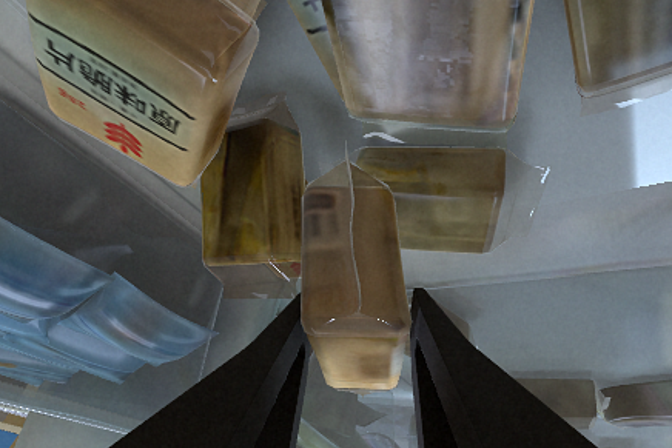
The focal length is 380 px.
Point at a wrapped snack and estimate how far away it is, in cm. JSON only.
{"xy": [335, 239], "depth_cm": 9.7}
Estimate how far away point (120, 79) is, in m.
0.109
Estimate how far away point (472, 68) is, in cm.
8.5
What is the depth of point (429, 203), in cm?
16.7
